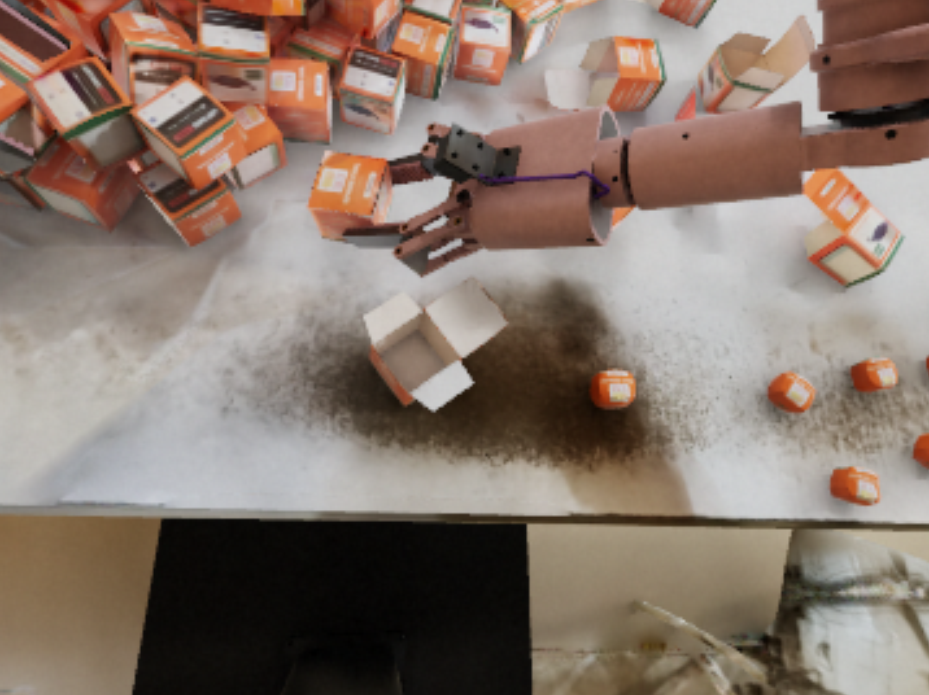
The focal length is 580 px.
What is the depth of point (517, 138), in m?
0.37
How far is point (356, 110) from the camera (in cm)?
51.8
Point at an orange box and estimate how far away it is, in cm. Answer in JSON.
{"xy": [361, 175], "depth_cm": 42.6}
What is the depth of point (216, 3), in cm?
43.3
